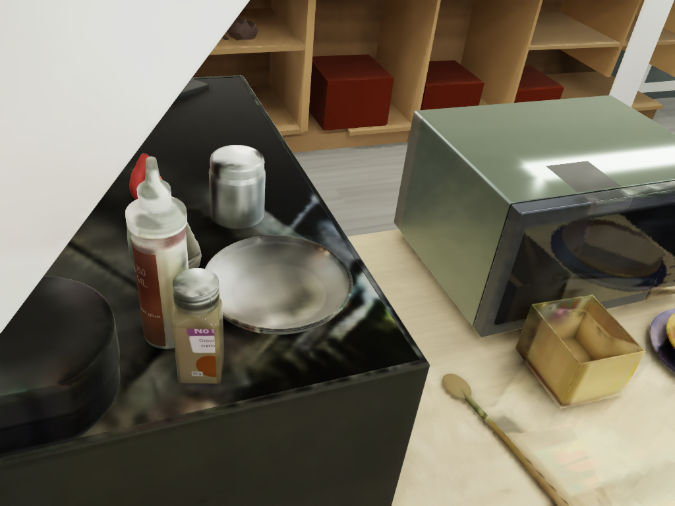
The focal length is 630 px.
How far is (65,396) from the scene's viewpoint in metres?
0.434

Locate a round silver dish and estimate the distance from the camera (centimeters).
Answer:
(260, 276), 61.6 centimeters

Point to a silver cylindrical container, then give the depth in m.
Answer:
(233, 180), 0.657 m

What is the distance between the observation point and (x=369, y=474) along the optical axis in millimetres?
638

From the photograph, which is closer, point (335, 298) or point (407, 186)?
point (335, 298)

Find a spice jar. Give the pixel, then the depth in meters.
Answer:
(190, 355), 0.494 meters

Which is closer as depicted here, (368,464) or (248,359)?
(248,359)

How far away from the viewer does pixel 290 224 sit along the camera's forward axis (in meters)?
0.711

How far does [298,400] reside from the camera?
1.709 feet

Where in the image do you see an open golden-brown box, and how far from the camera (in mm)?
(587, 335), 1173 mm

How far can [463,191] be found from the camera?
1142 millimetres

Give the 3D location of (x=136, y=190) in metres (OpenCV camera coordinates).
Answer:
(-0.224, -0.070, 0.699)

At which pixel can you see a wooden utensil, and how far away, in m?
[464, 389], 1.073 m

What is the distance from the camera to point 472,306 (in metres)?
1.171

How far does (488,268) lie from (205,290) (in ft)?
2.407

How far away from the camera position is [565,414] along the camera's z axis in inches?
41.86

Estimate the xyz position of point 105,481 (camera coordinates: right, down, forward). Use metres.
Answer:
(-0.183, 0.180, 0.494)

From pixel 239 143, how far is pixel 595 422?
0.741 metres

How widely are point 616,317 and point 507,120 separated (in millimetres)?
458

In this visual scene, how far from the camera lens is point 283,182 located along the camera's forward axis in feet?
2.568

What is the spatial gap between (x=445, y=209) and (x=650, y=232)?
37.4cm

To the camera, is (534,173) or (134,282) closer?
(134,282)
